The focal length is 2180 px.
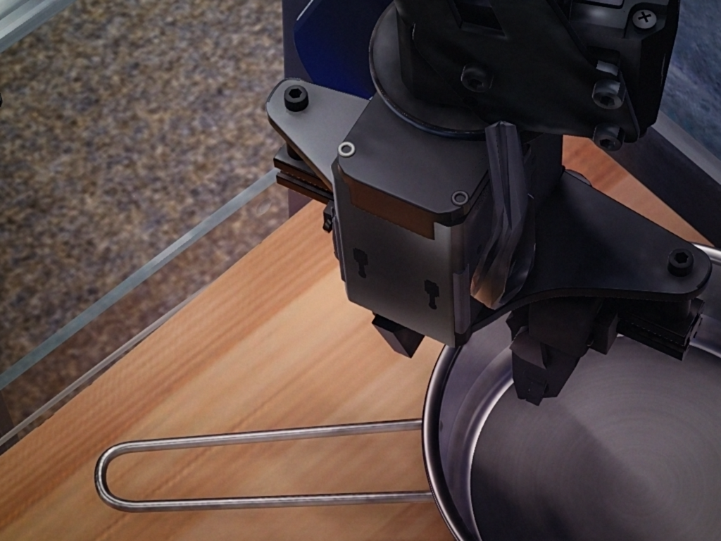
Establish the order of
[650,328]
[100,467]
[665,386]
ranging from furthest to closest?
1. [665,386]
2. [100,467]
3. [650,328]

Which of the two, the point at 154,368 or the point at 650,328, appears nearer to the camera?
the point at 650,328

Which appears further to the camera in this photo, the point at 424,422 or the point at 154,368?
the point at 154,368

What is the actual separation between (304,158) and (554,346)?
6.5cm

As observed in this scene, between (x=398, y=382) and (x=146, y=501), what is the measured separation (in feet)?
0.255

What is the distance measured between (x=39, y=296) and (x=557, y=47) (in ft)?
2.682

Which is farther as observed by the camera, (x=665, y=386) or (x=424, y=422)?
(x=665, y=386)

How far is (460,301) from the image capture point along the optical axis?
16.09 inches

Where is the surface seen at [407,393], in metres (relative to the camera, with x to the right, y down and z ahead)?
(0.011, 0.029, 0.518)

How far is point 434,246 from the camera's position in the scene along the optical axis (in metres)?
0.396

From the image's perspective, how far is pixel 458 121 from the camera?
392 mm

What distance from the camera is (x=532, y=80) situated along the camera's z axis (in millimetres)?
371

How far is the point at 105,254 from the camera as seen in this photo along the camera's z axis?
116.4 centimetres

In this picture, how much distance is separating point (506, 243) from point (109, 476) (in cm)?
16.1

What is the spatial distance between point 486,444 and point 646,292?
9.5cm

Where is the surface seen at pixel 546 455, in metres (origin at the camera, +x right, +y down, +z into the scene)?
(0.043, 0.043, 0.507)

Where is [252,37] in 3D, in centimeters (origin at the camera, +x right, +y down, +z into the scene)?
(-6.1, -13.2, 123.6)

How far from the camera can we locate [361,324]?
0.528 meters

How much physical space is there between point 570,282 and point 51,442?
0.150 metres

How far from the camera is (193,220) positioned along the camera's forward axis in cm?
117.4

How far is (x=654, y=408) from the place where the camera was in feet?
1.678

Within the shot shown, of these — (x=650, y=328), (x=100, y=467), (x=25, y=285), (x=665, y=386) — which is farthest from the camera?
(x=25, y=285)

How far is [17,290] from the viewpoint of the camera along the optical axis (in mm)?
1155
